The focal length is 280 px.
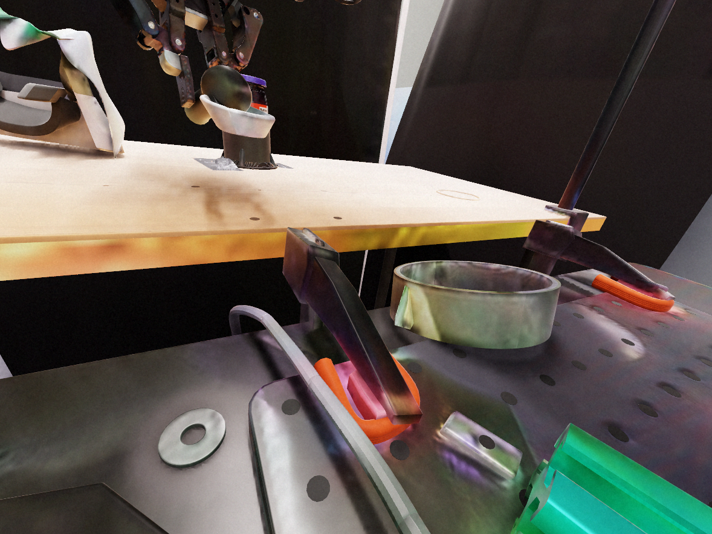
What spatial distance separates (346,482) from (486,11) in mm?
1143

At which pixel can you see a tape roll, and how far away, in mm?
(449, 292), 123 mm

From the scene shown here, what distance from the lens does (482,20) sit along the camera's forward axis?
83.7 centimetres

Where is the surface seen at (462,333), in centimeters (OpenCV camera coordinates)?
(4.7, 2.9, 12.4)

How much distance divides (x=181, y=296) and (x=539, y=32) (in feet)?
4.313

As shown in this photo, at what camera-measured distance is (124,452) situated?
0.270 feet

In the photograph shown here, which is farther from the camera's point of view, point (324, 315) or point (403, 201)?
point (403, 201)

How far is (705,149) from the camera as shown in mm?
545

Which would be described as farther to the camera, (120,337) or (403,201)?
(120,337)

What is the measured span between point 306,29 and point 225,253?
3.276 feet

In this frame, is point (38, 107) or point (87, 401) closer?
point (87, 401)

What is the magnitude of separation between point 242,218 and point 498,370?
219mm

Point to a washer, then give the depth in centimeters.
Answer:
[187, 453], 8.2 centimeters

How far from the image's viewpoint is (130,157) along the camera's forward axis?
17.24 inches

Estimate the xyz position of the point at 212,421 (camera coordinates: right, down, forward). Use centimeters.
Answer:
(-4.8, 5.2, 9.2)

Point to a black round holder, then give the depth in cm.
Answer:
[234, 154], 48.9 cm

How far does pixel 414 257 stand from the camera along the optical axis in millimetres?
1057

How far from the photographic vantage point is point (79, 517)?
6.4 centimetres

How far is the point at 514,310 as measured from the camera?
0.119 metres

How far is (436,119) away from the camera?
0.963 m
